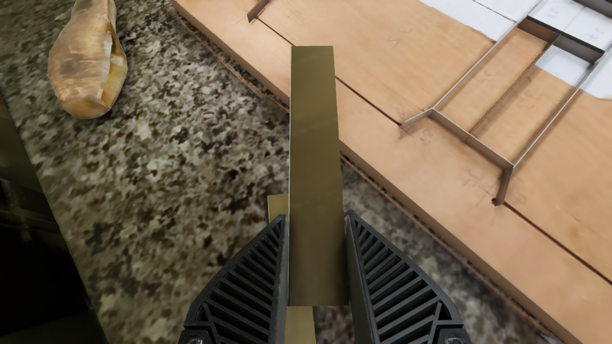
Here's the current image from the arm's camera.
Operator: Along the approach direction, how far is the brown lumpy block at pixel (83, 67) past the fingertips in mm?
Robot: 144
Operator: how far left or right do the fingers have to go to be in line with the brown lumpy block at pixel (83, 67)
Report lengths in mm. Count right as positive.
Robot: -180
